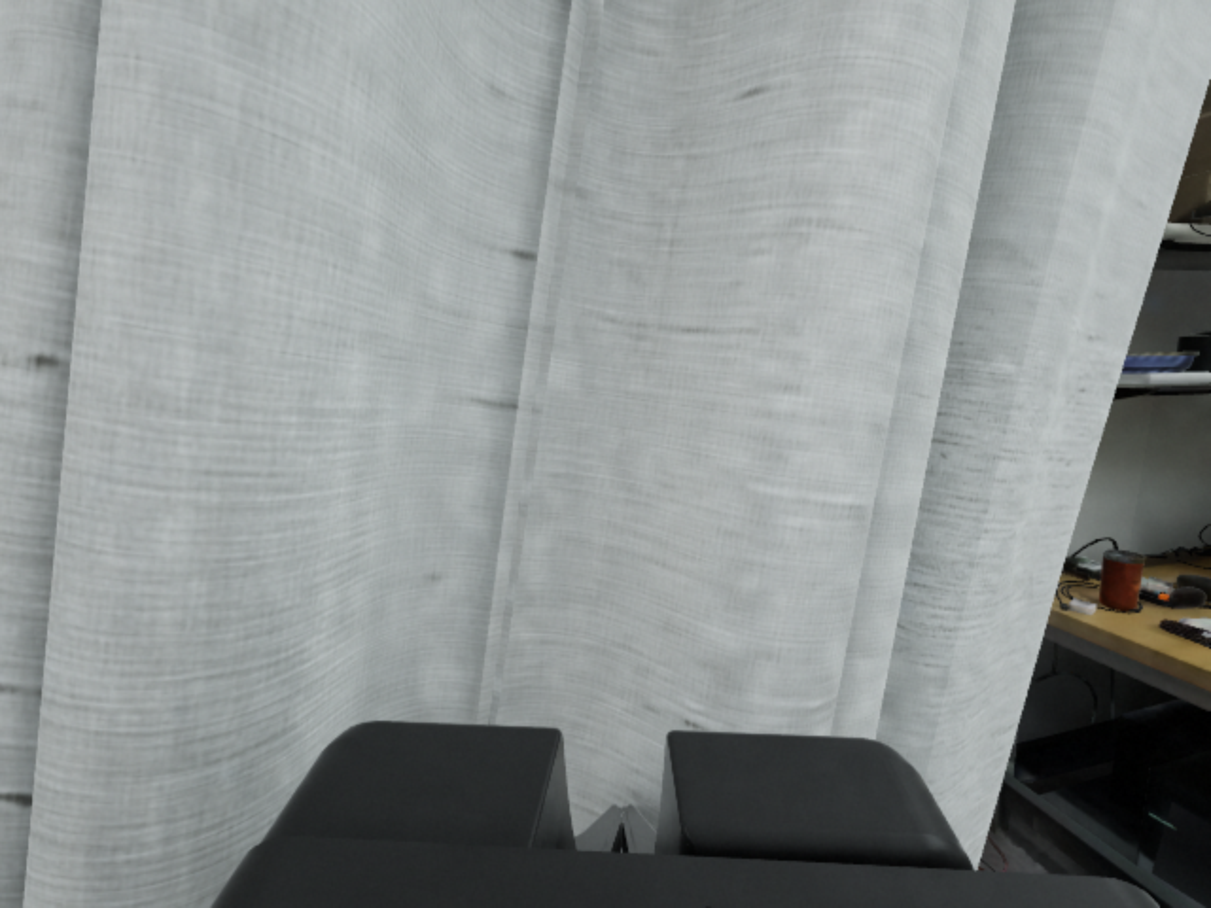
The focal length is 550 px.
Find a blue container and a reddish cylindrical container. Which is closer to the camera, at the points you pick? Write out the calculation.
Blue container: at (1151, 360), depth ≈ 126.9 cm
Reddish cylindrical container: at (1117, 570), depth ≈ 145.6 cm
Compare the depths: 126.9 < 145.6
Answer: blue container
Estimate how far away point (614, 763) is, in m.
0.147
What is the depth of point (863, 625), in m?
0.148
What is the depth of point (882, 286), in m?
0.119
